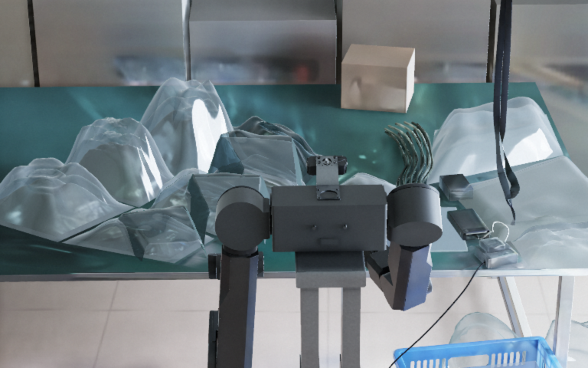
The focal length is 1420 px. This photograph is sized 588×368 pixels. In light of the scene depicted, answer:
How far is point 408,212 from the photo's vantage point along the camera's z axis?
3.221 metres

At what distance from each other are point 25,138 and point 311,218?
1.855 metres

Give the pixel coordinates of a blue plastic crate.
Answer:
[530,344]

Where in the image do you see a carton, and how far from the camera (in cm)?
[393,66], 491.2 cm

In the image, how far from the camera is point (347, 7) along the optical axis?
518.0 cm

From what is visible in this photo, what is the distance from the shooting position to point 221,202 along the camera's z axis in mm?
3261

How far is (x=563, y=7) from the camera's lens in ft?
16.997

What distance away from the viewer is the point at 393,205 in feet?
10.687

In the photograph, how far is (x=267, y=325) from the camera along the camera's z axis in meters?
5.121

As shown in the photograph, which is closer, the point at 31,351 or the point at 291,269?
the point at 291,269

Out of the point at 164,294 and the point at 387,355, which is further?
the point at 164,294

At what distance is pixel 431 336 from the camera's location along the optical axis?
5.045 m

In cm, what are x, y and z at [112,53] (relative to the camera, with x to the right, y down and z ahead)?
(-66.5, -47.9, 522.9)

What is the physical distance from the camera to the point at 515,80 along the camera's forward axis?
5.301 metres

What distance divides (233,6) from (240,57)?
0.725ft

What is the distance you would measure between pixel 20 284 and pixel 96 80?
2.737ft

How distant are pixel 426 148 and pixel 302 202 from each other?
142.0 centimetres

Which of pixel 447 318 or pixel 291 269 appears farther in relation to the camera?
pixel 447 318

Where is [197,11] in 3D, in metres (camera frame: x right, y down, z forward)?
(-0.361, -0.640, 5.303)
